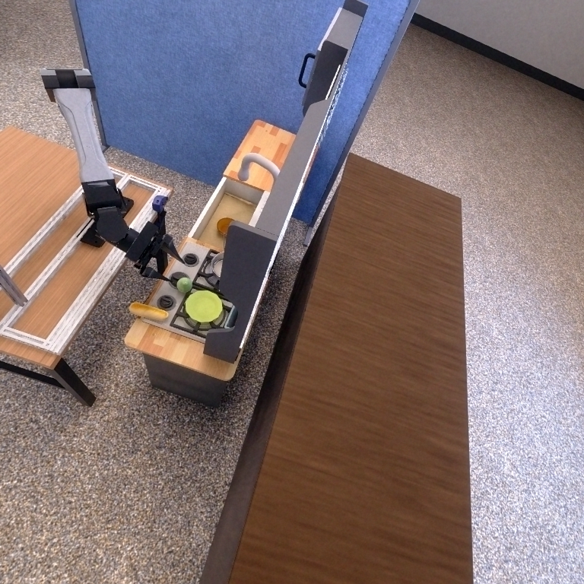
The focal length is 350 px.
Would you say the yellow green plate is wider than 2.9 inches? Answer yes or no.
Yes
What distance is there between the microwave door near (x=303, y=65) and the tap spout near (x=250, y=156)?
11.0 inches
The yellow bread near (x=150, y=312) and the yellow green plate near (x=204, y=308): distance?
5.4 inches
